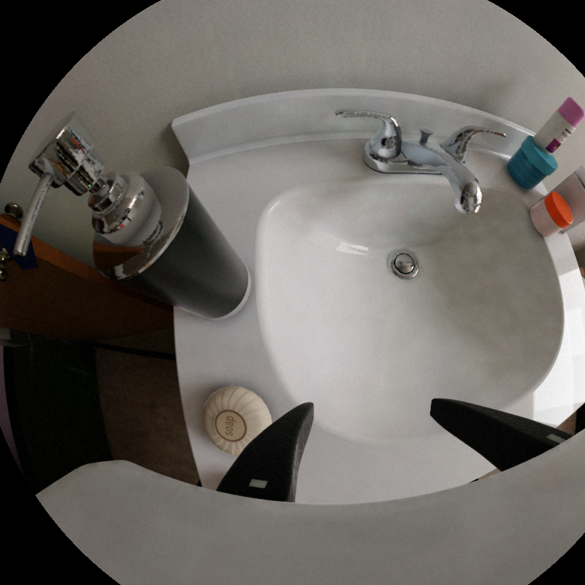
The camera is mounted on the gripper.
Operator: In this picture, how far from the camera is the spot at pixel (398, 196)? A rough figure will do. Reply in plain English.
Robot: That's 28 centimetres.
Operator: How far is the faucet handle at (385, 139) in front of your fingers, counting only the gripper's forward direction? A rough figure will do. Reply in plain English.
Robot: 6 centimetres from the fingertips.
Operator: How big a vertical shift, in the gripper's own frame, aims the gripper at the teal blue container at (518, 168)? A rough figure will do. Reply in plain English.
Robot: I'd say 29 centimetres up.
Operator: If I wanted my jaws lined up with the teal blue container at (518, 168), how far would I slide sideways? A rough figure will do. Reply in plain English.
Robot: About 27 centimetres right, I think.
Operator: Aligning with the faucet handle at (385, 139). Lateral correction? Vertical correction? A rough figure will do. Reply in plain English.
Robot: Go 3 centimetres right and 25 centimetres up.
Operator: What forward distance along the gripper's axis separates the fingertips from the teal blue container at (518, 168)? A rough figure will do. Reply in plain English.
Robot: About 9 centimetres, forward only.
